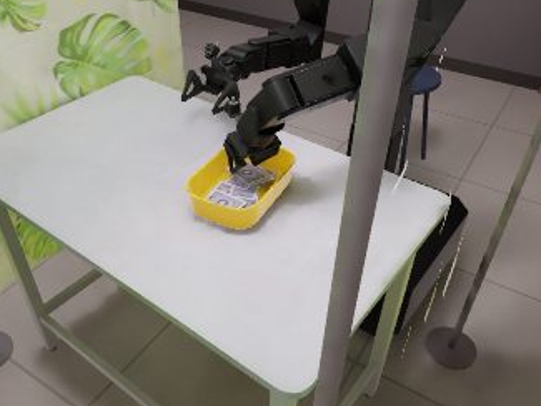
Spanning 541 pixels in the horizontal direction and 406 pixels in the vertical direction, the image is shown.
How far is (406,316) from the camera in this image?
1682mm

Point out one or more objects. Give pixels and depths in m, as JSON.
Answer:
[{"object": "yellow storage box", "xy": [205, 185], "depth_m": 1.094}]

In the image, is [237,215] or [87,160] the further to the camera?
[87,160]

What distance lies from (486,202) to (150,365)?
1.609m

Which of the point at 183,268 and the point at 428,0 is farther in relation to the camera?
the point at 428,0

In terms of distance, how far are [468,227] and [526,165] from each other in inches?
39.04

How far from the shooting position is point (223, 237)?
3.265 ft

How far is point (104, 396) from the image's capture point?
1.515 m

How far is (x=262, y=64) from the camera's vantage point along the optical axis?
1.358 m

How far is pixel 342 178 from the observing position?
115.9cm

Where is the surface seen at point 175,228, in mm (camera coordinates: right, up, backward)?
(-189, -51, -1011)

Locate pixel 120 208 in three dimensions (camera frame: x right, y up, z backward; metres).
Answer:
(-0.312, -0.012, -1.055)

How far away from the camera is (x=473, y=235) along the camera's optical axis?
214.7 cm

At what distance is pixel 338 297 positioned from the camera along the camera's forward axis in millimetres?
398

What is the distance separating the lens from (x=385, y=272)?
934 mm

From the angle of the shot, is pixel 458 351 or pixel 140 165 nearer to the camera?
pixel 140 165

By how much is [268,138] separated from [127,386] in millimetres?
798

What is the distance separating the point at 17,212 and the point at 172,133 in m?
0.421
